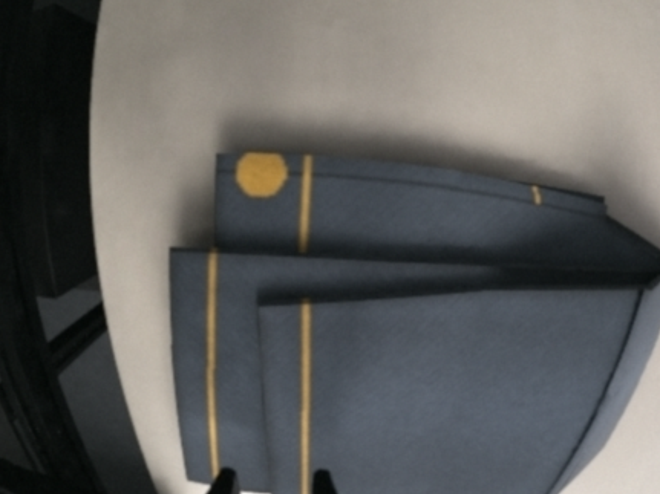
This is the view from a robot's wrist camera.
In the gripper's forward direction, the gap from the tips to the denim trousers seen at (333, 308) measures 15 mm.
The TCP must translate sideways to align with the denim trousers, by 20 mm to the right.
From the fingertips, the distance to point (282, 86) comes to 143 mm.
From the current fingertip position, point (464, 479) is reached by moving 87 mm to the right, 24 mm down and 13 mm forward.
